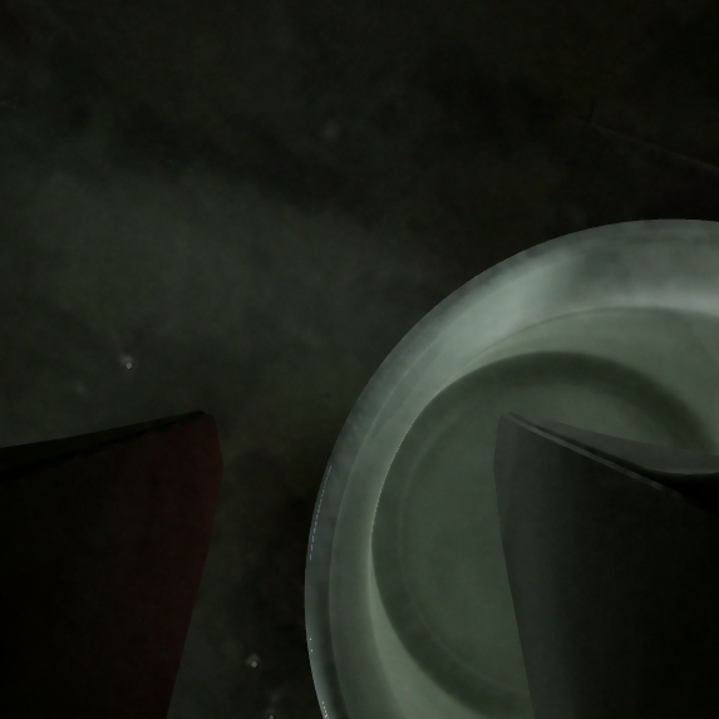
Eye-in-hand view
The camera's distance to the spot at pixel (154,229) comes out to 20.5 cm.
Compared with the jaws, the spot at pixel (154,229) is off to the left.
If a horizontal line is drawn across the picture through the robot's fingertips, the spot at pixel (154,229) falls above it.
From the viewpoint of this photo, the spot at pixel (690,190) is 20.7 cm away.
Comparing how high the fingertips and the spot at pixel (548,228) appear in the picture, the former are lower.
